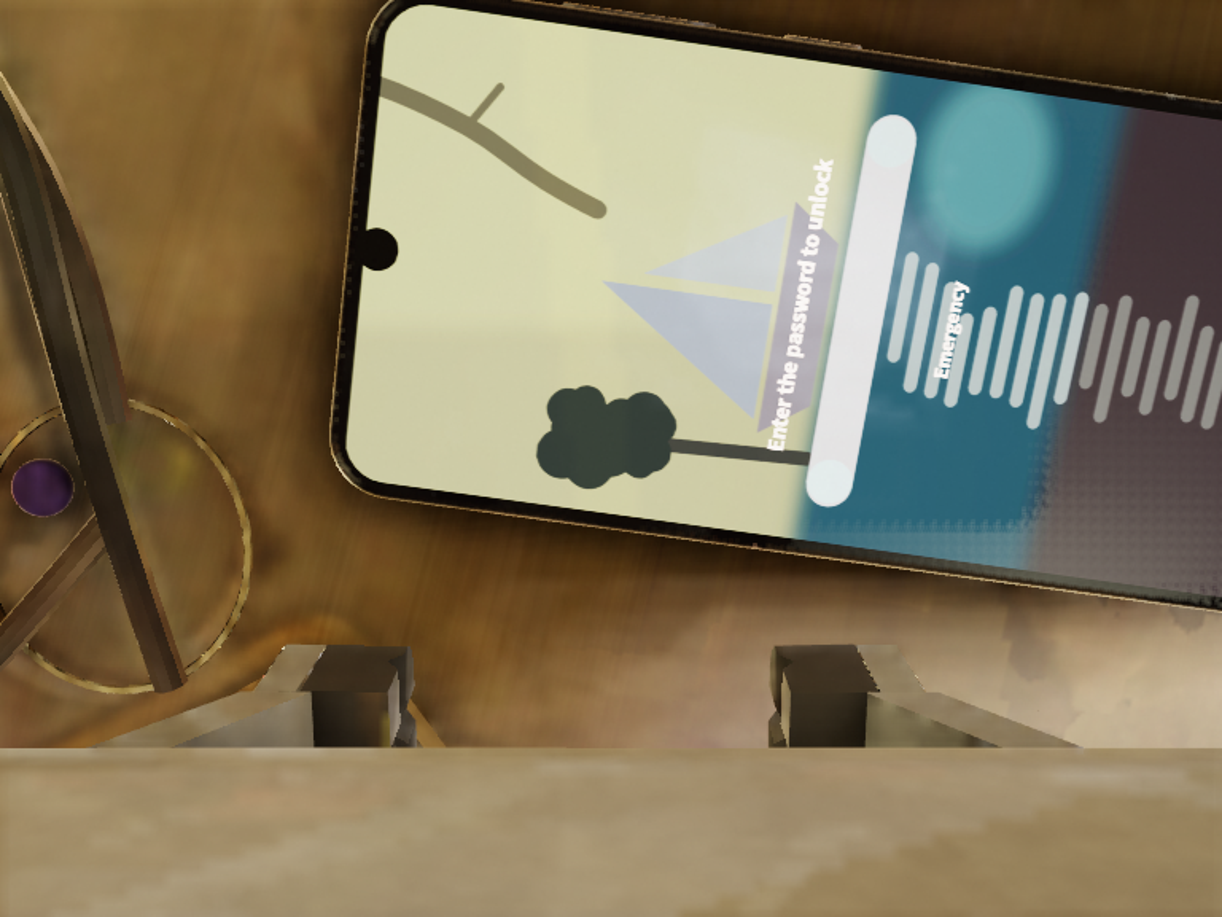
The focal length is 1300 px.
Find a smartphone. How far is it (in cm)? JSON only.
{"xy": [603, 346], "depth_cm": 19.2}
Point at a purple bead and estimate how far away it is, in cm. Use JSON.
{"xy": [38, 494], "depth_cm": 20.3}
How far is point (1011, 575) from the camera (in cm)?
19.9
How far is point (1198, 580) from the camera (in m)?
0.199
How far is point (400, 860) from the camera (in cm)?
8.7
